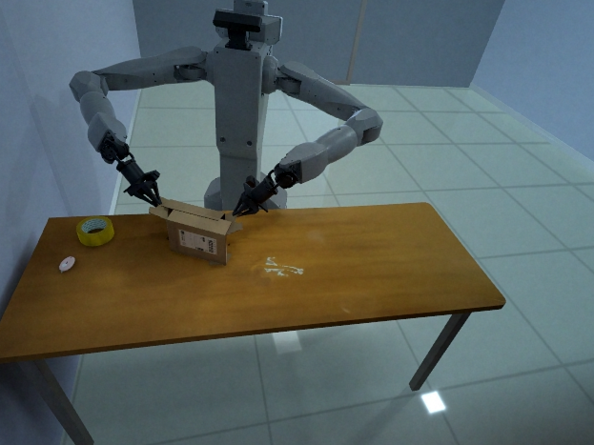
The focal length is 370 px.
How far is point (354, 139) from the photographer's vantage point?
1285 mm

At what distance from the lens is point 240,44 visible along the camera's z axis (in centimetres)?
140.3

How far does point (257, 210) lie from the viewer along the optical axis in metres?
1.19

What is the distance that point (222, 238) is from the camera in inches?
46.06

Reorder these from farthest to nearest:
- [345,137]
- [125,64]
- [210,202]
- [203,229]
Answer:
[210,202]
[125,64]
[345,137]
[203,229]

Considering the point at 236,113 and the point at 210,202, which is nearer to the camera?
the point at 236,113

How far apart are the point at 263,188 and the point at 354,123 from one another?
1.370 feet

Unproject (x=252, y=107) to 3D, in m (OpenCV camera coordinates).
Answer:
(-0.187, -0.480, 1.546)

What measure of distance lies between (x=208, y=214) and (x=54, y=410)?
798 mm

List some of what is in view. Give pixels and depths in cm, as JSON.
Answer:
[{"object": "brown cardboard box", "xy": [187, 239], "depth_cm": 121.5}]

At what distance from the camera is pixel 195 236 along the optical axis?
1196mm

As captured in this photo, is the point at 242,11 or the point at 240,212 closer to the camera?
the point at 240,212

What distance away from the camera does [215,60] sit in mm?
1438

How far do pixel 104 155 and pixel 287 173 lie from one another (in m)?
0.58

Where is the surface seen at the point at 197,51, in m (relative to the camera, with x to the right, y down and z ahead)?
(-0.414, -0.711, 1.547)

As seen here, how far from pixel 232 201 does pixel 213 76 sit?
0.64 meters

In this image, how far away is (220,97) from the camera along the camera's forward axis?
1.53 metres

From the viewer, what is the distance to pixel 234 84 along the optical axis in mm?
1491
